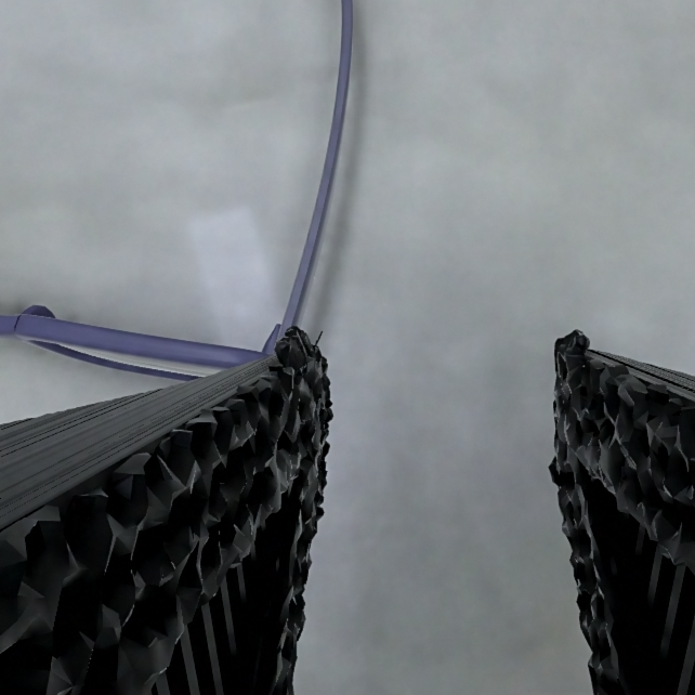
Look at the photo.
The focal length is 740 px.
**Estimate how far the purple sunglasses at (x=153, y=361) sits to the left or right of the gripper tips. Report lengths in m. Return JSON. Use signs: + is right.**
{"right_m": -0.067}

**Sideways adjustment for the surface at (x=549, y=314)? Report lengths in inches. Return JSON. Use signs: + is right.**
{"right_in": 1.4}

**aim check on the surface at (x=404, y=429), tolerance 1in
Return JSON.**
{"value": false}

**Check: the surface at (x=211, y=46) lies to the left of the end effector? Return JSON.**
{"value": true}

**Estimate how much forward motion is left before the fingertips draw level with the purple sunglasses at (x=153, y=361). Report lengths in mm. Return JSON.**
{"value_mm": 68}

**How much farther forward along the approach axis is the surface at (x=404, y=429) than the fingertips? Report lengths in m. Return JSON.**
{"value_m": 0.084}

